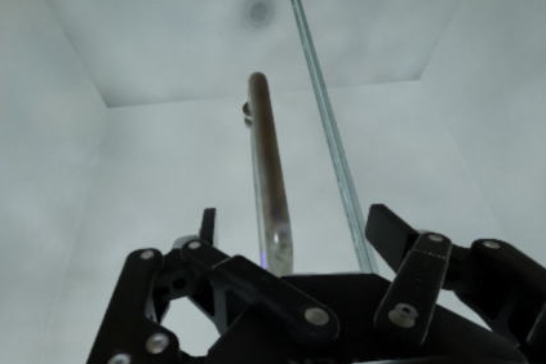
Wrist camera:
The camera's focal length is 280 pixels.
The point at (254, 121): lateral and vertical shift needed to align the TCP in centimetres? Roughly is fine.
1 left / 4 up

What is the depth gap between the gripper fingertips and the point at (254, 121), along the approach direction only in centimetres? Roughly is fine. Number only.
9

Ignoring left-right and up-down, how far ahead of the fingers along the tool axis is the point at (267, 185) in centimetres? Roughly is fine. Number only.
3

